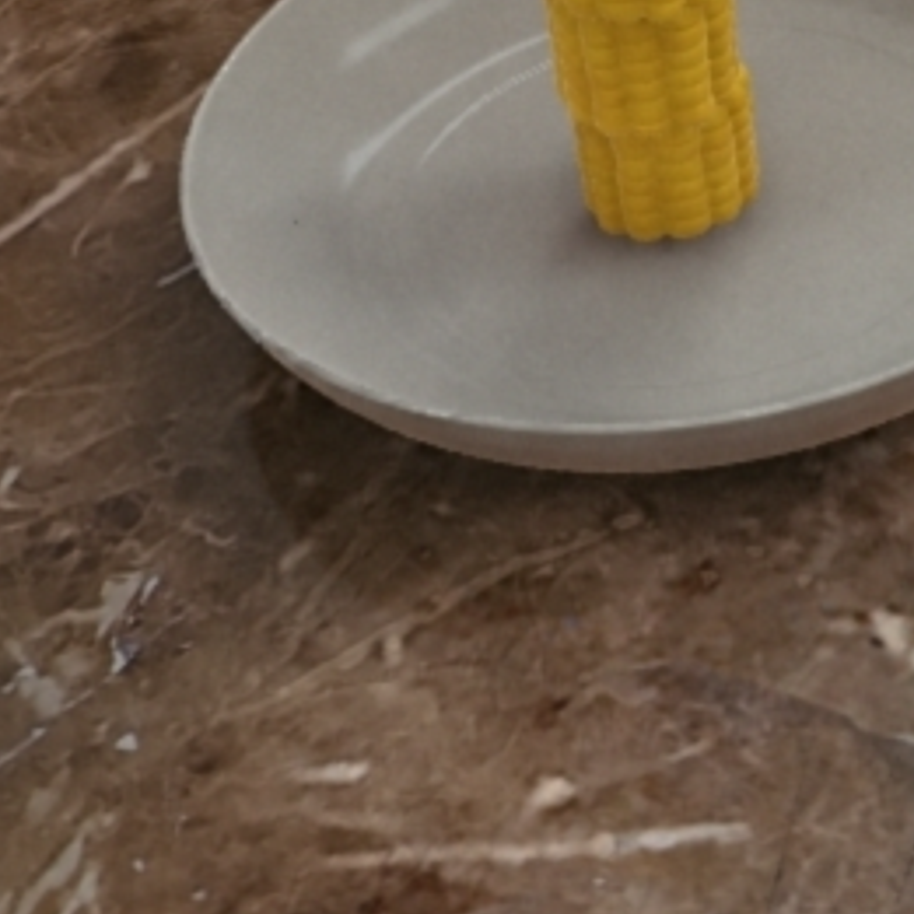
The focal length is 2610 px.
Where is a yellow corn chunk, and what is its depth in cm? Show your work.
Position in the image: (695, 50)
Opposite edges: (553, 58), (738, 55)
Span in pixels = sqrt((738 - 553)^2 + (58 - 55)^2) = 185 px
Physical span ≈ 4.5 cm
Depth = focal length * physical span / span in pixels = 2610 * 4.5 / 185 = 63.5 cm
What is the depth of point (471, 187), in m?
0.687
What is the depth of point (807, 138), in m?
0.676
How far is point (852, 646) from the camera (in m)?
0.545
